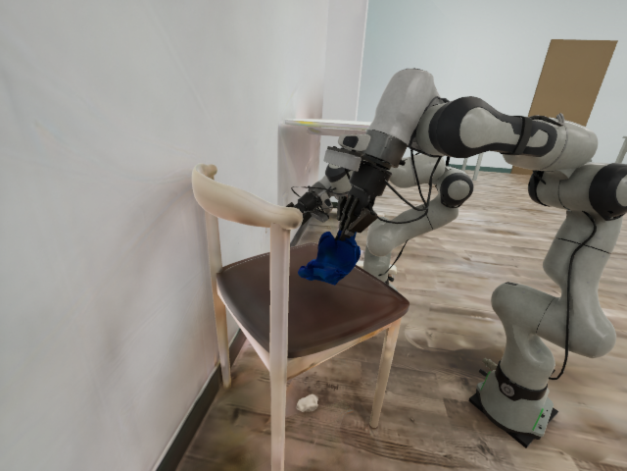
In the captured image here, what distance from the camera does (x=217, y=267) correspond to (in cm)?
74.8

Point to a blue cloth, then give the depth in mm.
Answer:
[338, 254], 636 mm

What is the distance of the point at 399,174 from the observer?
3.488ft

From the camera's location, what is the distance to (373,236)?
3.651 ft

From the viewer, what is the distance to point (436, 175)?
1051 millimetres

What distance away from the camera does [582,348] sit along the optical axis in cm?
67.3

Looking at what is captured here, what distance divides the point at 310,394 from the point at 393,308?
0.448 metres

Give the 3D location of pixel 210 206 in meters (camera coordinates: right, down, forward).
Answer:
(-0.164, -0.046, 0.471)

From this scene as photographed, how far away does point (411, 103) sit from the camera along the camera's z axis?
544 mm

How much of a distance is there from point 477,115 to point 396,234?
0.666 m

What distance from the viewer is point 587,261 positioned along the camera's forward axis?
0.681m

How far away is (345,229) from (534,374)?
64.0 cm

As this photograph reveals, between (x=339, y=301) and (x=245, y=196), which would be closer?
(x=245, y=196)

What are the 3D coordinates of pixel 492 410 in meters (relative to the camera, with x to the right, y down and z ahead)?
(0.516, 0.505, 0.857)

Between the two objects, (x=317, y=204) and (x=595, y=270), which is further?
(x=317, y=204)

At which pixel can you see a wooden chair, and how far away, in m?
[305, 322], 0.579 m

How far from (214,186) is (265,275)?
33.0cm

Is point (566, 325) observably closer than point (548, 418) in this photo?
Yes

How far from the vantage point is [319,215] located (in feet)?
4.032
